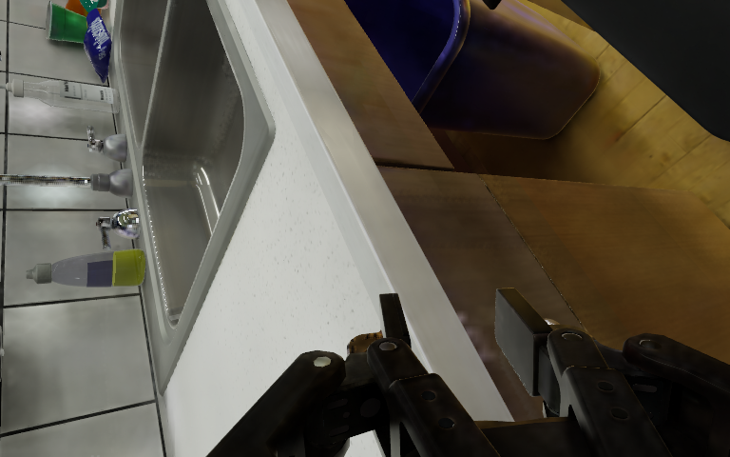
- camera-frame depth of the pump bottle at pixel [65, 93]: 92.5 centimeters.
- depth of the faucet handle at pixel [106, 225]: 79.4 centimeters.
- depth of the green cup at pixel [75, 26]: 112.6 centimeters.
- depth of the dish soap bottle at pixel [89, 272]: 73.0 centimeters.
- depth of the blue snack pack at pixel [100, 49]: 107.1 centimeters.
